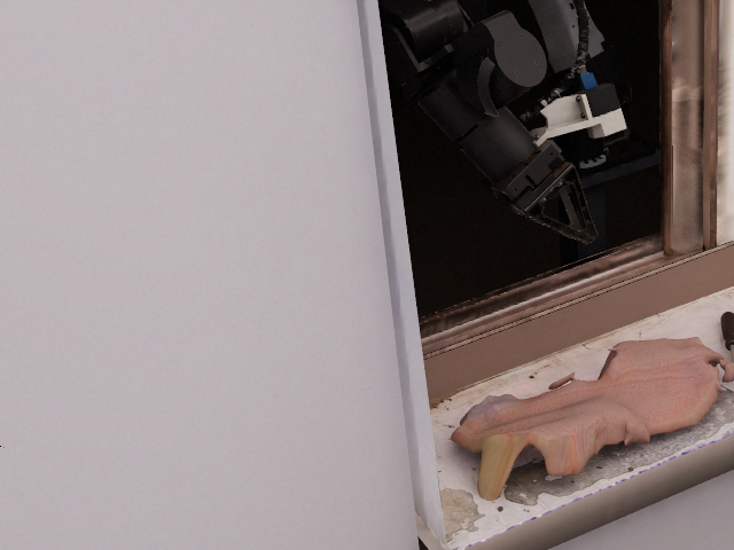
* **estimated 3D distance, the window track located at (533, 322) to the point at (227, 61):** 0.552m
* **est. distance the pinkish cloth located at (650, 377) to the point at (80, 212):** 0.600m
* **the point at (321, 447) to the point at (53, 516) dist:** 0.218m
